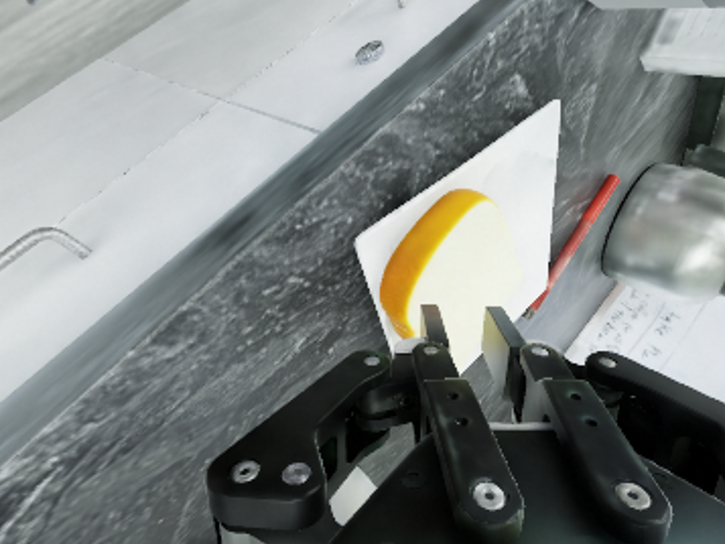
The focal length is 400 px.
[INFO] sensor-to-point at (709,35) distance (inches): 11.7
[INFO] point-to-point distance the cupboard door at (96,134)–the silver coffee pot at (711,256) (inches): 25.9
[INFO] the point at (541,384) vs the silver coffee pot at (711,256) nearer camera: point at (541,384)
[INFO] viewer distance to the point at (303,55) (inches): 13.6
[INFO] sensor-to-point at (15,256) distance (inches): 9.7
